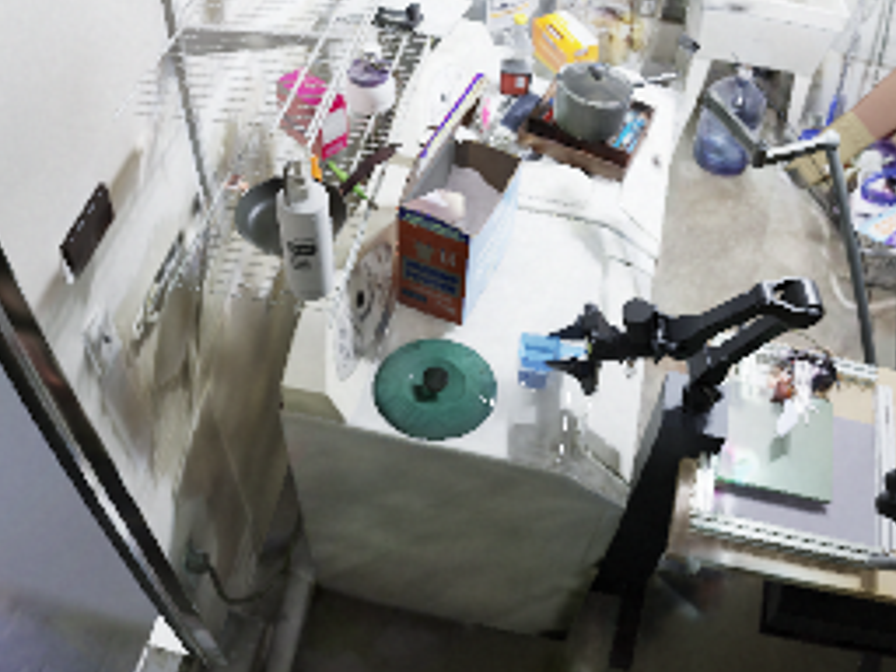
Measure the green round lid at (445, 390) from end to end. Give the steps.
Actual span ≈ 24.5 cm
Endpoints: (371, 390), (497, 390)
Apparent span = 497 - 371 = 126 px
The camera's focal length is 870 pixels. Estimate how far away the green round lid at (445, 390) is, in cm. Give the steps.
Depth = focal length × actual span / apparent span = 870 × 24.5 / 126 = 169.2 cm
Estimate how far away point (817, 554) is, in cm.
155.3
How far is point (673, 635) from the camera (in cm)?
223.7
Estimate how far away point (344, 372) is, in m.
1.665
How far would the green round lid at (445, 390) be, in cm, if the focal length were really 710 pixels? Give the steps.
Depth = focal length × actual span / apparent span = 710 × 24.5 / 126 = 138.1 cm
